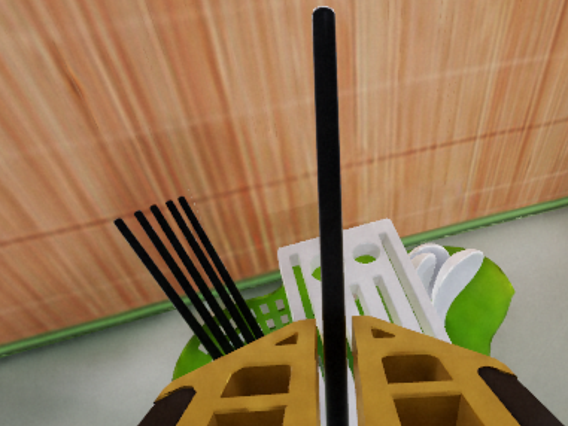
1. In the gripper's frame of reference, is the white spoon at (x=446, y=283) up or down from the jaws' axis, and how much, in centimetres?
down: 11.7
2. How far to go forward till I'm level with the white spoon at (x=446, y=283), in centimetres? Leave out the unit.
15.6
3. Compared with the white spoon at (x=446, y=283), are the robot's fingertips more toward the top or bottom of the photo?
bottom
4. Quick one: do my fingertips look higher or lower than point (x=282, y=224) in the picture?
lower
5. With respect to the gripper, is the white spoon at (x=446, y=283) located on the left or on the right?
right
